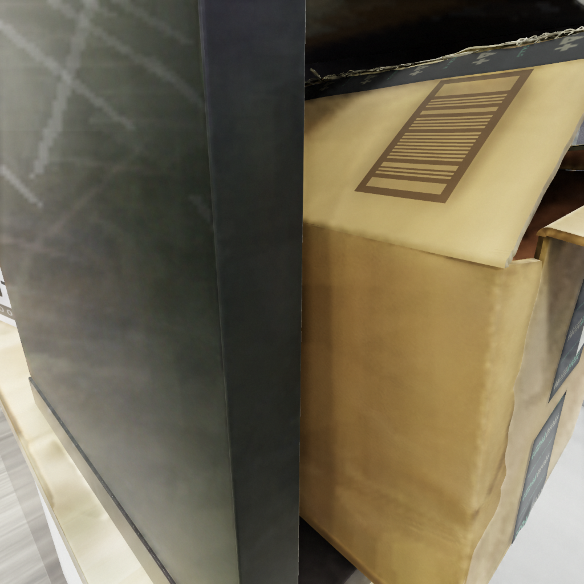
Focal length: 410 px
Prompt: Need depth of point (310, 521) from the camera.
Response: 28.2 cm

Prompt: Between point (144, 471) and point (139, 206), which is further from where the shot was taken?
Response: point (144, 471)

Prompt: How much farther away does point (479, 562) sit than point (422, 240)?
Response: 7.8 cm

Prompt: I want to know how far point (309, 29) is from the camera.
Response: 34.6 cm

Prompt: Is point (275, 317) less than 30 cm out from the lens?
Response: yes

